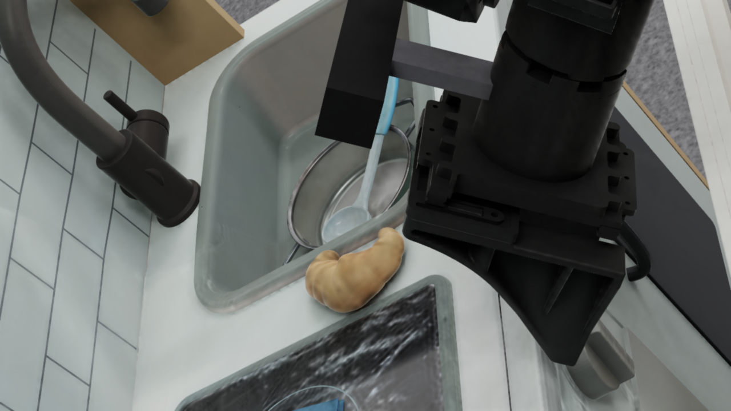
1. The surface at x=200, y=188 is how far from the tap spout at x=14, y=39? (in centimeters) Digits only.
16.1
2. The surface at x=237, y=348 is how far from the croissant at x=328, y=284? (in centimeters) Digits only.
8.6
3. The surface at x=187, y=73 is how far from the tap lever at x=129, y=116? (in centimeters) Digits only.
11.4
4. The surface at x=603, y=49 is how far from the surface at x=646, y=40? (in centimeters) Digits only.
125.0
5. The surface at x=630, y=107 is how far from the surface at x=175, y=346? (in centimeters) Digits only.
40.2
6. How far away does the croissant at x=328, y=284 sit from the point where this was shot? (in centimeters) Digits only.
87.9
